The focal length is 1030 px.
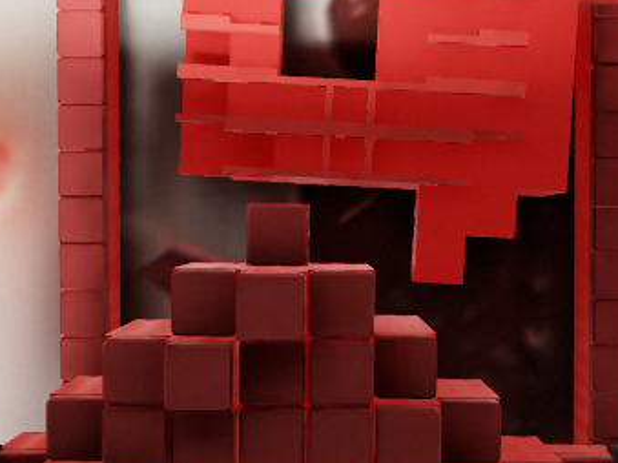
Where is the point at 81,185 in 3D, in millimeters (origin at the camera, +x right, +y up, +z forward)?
(-34, 7, 156)

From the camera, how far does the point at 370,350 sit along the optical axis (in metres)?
0.105

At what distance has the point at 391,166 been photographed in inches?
5.82

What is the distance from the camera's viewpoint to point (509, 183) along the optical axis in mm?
148

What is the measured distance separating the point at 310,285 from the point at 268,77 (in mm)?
50

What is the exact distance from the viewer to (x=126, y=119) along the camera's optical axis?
6.56 inches

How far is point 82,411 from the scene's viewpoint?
0.110 meters

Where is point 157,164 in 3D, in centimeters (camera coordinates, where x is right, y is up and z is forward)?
(-2.4, 1.1, 16.6)

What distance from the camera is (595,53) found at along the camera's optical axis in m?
0.154

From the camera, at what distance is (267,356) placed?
10.5 cm

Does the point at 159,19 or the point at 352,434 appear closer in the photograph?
the point at 352,434

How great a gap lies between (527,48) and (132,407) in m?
0.078

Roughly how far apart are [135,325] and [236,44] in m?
0.049

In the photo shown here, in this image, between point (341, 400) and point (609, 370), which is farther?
point (609, 370)

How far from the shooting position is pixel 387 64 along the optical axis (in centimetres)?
14.8

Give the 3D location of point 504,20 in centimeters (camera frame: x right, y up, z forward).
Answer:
(2.8, 3.0, 14.8)

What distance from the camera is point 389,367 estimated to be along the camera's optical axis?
0.110m

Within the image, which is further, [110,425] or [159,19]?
[159,19]

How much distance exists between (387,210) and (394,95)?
0.079 ft

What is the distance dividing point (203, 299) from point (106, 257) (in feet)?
0.181

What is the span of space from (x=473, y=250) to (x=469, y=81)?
3.2 centimetres
